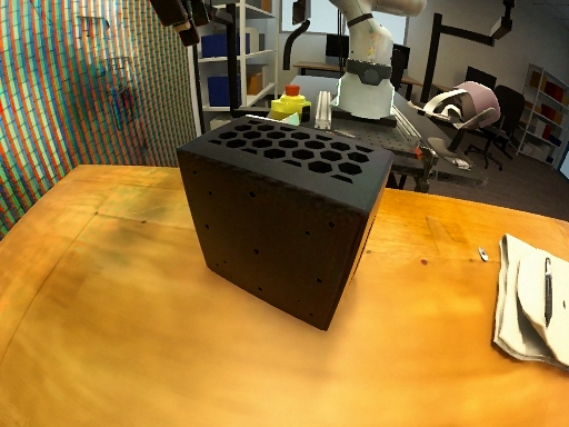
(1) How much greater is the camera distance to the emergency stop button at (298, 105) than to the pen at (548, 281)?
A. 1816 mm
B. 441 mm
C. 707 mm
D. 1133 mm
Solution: B
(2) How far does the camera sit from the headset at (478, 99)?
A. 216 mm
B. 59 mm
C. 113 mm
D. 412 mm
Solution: D
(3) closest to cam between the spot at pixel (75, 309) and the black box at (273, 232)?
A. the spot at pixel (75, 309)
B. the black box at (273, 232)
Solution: B
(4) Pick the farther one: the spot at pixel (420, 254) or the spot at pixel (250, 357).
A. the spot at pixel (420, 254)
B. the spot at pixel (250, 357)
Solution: A
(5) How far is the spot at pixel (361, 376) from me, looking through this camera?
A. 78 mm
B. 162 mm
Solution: B
